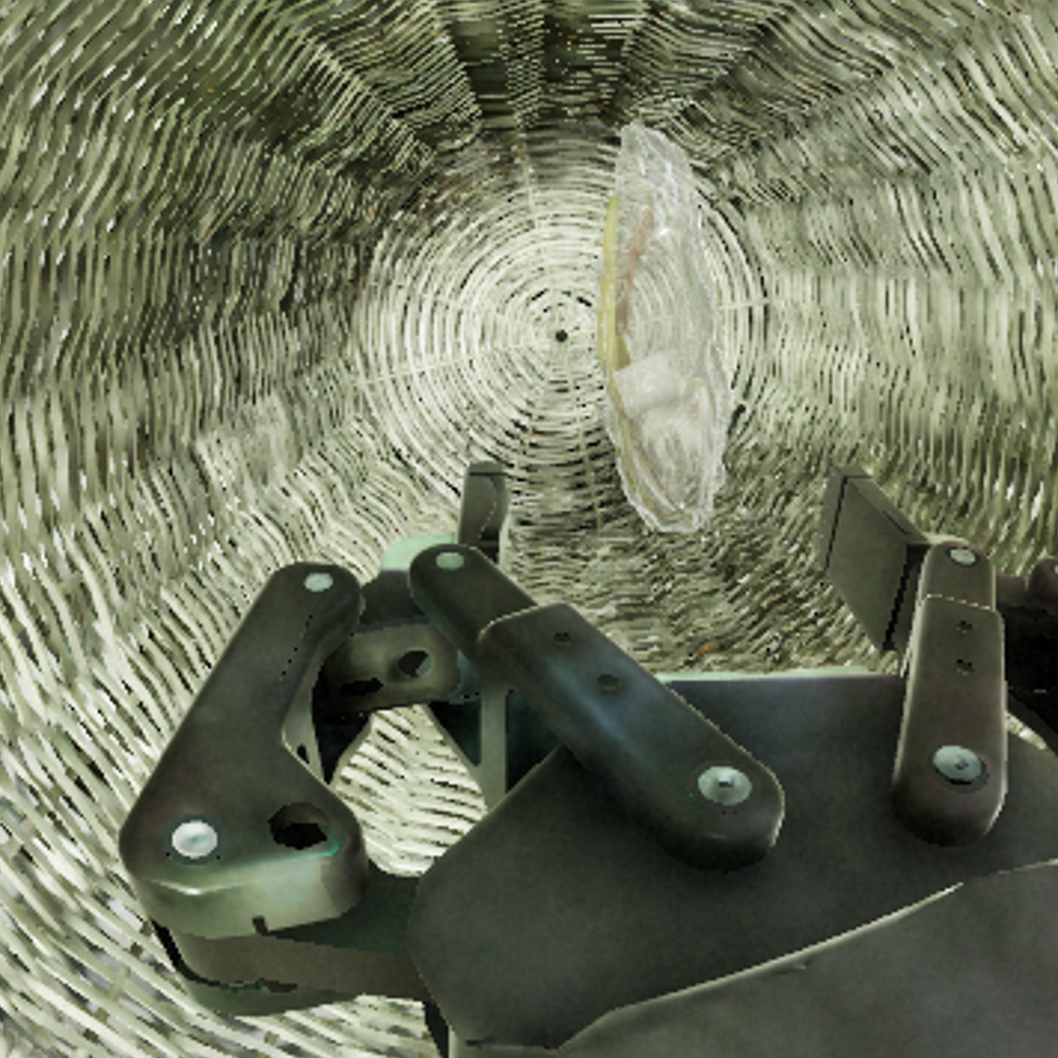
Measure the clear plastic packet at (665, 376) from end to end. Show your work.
True size ≈ 15.8 cm
Edges: (626, 128), (690, 531)
Apparent size = √((690 - 626)² + (531 - 128)²) = 408 px
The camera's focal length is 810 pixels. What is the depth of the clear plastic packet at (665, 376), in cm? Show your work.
Depth = focal length × true size / apparent size = 810 × 15.8 / 408 = 31.4 cm
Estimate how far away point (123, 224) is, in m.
0.156
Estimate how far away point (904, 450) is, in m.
0.240
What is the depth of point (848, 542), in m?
0.149
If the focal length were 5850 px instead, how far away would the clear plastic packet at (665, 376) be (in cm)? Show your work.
Depth = focal length × true size / apparent size = 5850 × 15.8 / 408 = 226.5 cm
